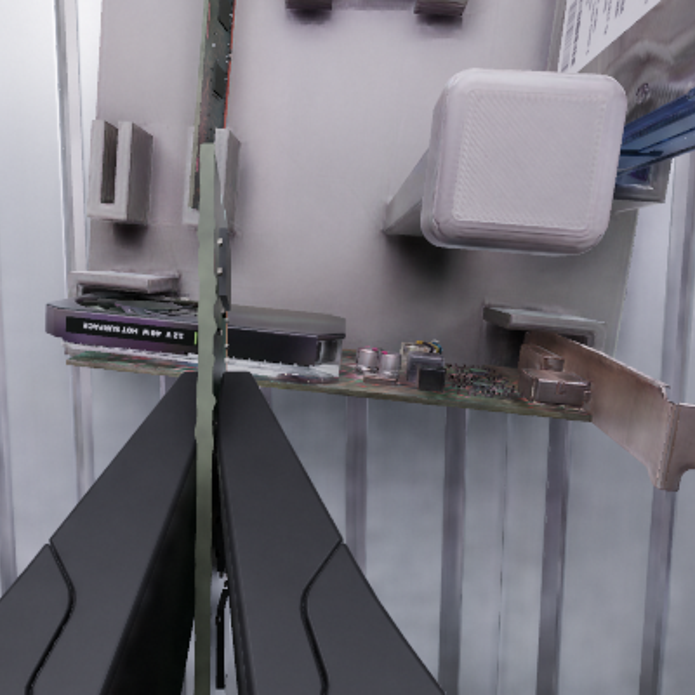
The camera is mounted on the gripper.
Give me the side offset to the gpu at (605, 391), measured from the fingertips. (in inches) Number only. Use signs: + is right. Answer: +3.7
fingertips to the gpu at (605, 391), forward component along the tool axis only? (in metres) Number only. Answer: 0.052
